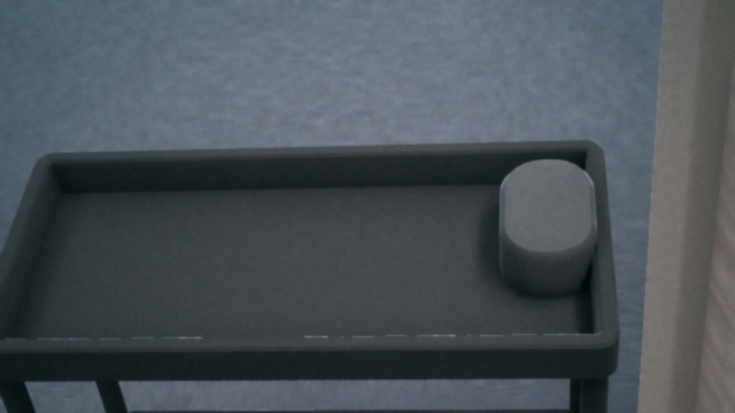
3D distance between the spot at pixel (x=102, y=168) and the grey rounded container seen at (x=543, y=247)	341 mm.
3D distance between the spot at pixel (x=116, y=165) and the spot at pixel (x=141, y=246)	70 mm.
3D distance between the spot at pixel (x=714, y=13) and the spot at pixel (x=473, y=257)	555 mm.
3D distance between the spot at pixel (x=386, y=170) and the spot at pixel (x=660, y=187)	534 mm.
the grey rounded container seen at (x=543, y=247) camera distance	902 mm.
